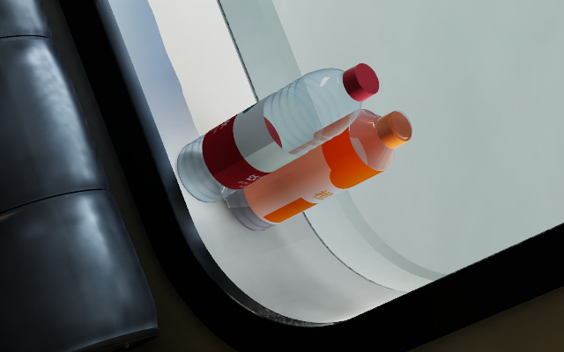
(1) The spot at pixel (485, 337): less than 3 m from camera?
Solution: Yes
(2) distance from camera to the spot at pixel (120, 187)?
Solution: The spot at pixel (120, 187) sits about 1.58 m away.
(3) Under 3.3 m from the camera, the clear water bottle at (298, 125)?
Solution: Yes
